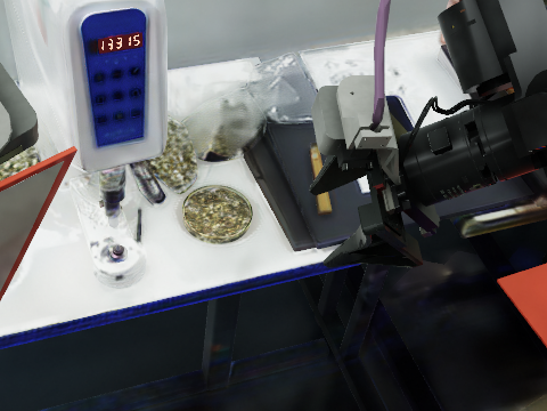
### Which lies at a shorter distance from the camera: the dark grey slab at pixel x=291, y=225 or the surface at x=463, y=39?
Should be the surface at x=463, y=39.

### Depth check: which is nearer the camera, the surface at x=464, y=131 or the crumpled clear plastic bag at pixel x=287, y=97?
Going with the surface at x=464, y=131.

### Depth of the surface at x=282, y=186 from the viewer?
The surface at x=282, y=186 sits about 106.0 cm away.

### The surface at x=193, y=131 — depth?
The camera is 109.3 cm from the surface at x=193, y=131.

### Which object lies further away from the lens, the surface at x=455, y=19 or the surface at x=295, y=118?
The surface at x=295, y=118.

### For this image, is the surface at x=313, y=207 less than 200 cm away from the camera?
yes

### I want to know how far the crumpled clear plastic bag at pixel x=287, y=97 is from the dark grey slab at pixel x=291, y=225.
About 21.6 cm.

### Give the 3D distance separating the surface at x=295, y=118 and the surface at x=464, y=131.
roughly 56.4 cm

